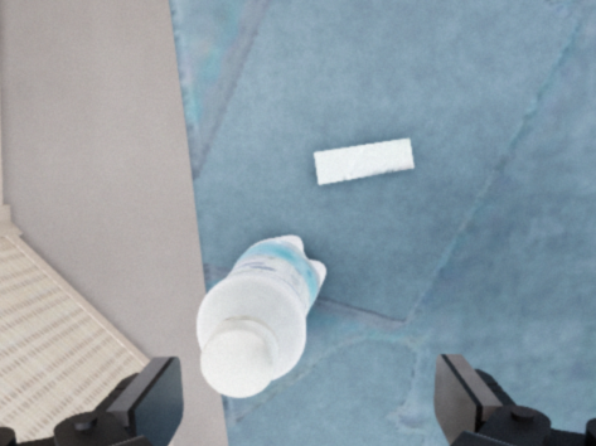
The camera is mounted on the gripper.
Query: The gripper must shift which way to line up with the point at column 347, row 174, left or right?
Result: right
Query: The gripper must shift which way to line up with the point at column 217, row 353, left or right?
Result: left
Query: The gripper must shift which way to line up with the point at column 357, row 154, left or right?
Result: right
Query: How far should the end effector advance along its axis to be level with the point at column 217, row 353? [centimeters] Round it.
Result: 4 cm
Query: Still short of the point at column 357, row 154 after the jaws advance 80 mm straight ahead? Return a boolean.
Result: true
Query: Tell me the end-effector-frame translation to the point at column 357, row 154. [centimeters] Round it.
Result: right: 3 cm, up: 8 cm, forward: 19 cm
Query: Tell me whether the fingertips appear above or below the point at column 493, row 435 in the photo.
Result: above
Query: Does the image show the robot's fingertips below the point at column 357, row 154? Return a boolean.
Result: true
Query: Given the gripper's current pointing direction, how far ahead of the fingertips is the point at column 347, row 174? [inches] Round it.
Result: 7 in
